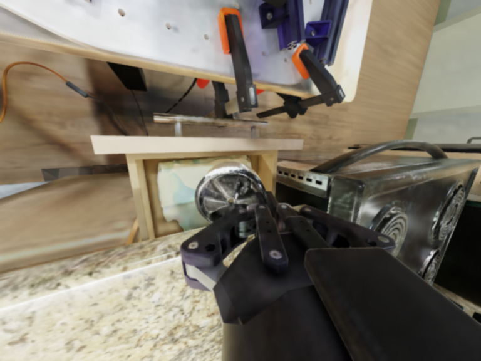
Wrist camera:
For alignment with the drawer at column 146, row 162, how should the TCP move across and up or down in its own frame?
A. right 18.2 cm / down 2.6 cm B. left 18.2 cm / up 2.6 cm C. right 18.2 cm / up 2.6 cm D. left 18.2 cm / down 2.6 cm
B
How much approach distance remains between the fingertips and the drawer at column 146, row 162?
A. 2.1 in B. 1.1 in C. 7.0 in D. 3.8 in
D
